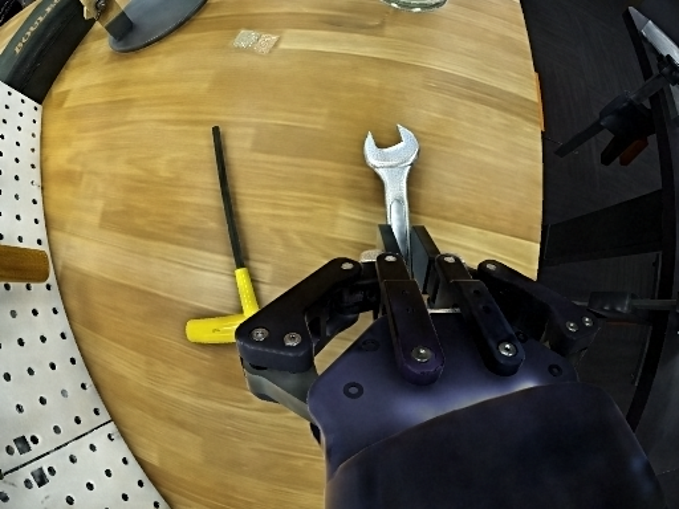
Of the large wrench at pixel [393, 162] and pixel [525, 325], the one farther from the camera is the large wrench at pixel [393, 162].
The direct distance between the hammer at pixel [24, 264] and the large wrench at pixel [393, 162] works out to 28 centimetres.
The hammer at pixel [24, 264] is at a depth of 14 centimetres.
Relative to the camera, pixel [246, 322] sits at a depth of 9 centimetres.
